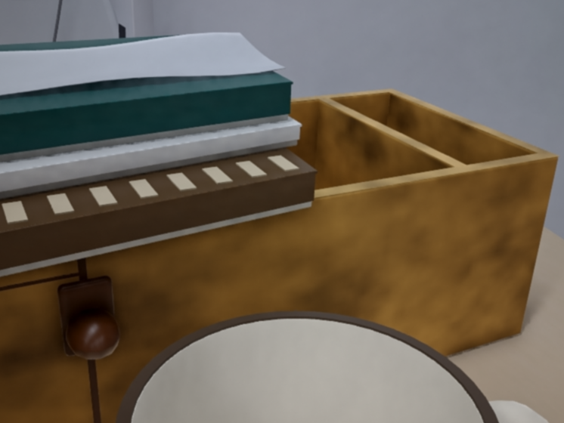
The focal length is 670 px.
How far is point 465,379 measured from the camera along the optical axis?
0.151 metres

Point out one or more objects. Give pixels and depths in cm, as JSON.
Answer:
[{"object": "white book", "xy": [19, 182], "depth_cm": 18.7}, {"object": "white rectangular sheet", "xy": [179, 50], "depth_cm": 25.8}]

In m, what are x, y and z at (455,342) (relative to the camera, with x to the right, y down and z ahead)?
(0.076, 0.058, 0.297)

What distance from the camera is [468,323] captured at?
29.6 centimetres

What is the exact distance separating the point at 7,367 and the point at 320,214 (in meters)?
0.111

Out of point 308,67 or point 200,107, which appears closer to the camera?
point 200,107

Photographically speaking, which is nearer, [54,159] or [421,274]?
[54,159]

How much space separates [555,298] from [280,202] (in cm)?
20.1

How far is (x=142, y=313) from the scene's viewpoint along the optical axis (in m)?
0.217

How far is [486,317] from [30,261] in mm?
203

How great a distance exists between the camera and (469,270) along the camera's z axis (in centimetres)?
28.2

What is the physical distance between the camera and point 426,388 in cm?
16.1

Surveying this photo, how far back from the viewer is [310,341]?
0.572ft

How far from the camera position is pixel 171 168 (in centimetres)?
21.4

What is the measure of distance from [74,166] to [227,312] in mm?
74

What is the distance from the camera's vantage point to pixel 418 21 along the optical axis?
4.393ft

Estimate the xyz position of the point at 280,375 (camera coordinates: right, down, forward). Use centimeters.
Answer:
(0.0, 4.3, 17.7)

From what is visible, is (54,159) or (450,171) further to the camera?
(450,171)
